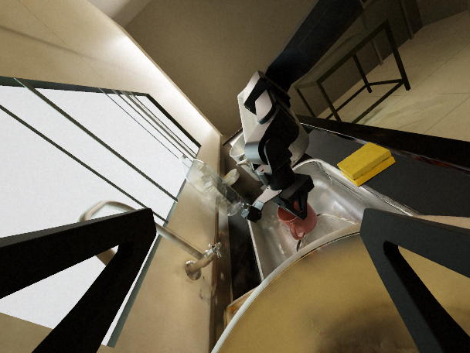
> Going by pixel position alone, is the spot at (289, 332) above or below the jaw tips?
Below.
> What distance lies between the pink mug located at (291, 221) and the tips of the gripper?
33 cm.
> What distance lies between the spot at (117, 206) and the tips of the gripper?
38 cm.
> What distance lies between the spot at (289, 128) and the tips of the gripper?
27 cm.
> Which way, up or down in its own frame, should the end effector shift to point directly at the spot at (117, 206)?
Down.
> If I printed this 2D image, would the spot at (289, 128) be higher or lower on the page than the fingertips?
Higher.
